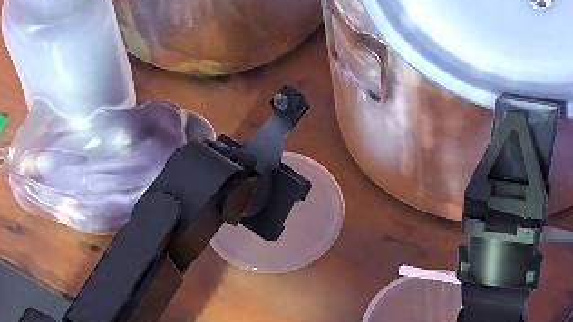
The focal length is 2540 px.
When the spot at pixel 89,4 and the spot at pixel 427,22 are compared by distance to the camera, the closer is the spot at pixel 427,22.
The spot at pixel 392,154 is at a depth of 2.48 metres.
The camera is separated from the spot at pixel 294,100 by 2.40 metres.
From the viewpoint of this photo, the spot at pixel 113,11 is 2.52 metres away.
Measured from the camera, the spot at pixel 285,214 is 2.41 metres away.
